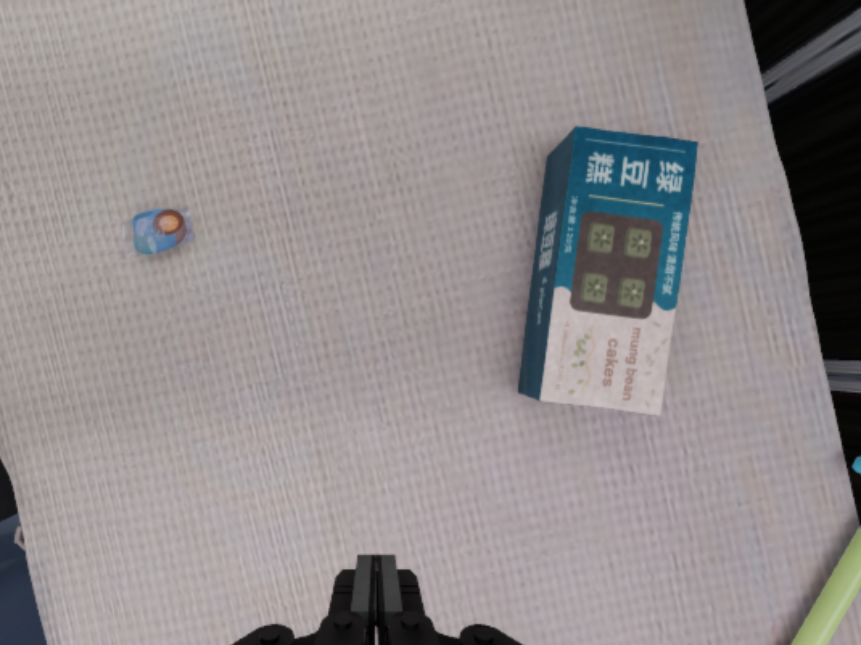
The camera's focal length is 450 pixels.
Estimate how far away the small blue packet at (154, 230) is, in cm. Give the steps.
Physical span ≈ 6.1 cm
Endpoints: (122, 238), (191, 222)
Apparent span = √((191 - 122)² + (238 - 222)²) = 71 px
Depth = focal length · physical span / apparent span = 450 · 6.1 / 71 = 38.7 cm
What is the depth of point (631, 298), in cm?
33.6
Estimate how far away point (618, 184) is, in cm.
33.5
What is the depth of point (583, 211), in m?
0.335
